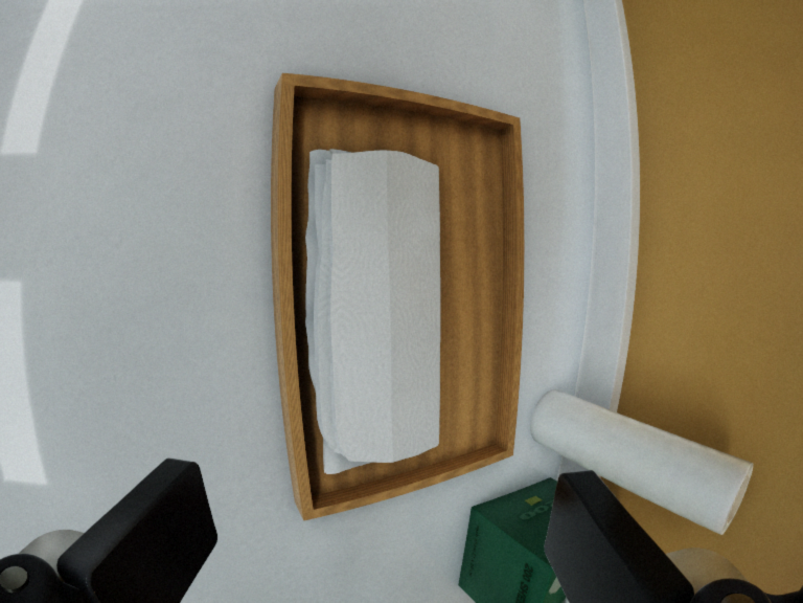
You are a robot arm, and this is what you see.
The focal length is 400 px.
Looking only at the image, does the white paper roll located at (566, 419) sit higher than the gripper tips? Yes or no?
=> yes
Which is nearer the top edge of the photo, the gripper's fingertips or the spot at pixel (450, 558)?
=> the gripper's fingertips
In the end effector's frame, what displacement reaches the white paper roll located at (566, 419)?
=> right 0.157 m / down 0.100 m / forward 0.245 m
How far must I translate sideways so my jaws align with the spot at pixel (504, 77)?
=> right 0.098 m
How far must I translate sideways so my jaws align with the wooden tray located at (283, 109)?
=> left 0.064 m
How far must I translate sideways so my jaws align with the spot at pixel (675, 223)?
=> right 0.269 m
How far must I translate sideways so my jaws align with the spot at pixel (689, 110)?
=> right 0.288 m
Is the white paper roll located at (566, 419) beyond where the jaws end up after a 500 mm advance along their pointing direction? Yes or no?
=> no
